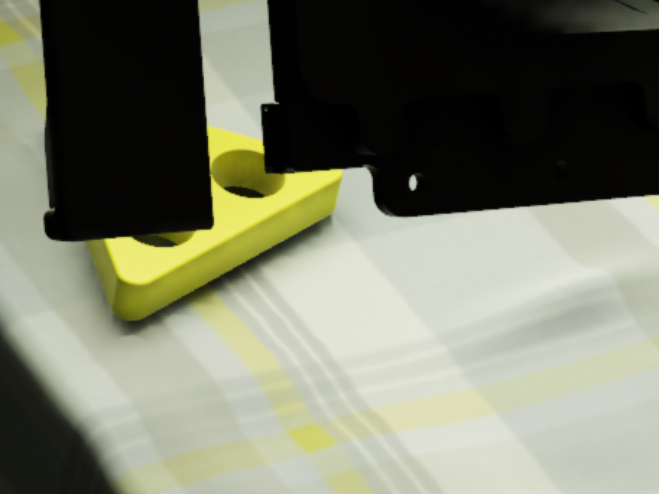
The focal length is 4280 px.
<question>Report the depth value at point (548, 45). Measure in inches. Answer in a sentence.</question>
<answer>In camera coordinates, point (548, 45) has a depth of 21.5 in.</answer>
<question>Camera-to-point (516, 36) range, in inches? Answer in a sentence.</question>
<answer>The camera is separated from point (516, 36) by 21.5 in.</answer>
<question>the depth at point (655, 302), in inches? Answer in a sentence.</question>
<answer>From the lens, point (655, 302) is about 28.7 in away.</answer>
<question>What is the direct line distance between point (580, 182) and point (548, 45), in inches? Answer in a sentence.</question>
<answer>Measured in 3D, the distance from point (580, 182) to point (548, 45) is 0.8 in.</answer>
